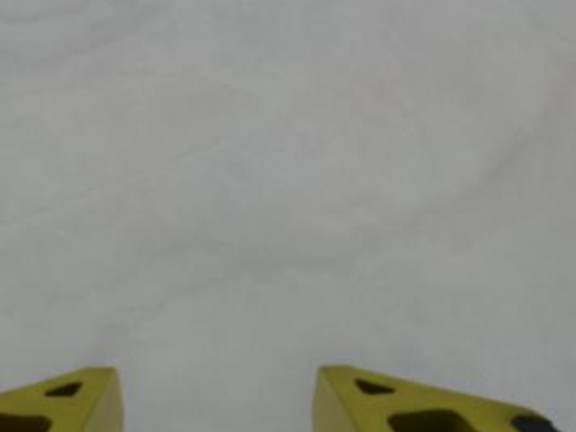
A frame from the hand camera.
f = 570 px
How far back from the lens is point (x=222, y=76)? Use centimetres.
20
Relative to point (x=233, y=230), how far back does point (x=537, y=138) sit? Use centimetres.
3
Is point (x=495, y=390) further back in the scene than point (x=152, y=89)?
no
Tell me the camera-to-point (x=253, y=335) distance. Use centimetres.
17
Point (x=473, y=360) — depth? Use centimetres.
17
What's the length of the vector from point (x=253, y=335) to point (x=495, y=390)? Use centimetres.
8
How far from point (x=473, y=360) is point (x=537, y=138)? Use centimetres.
10
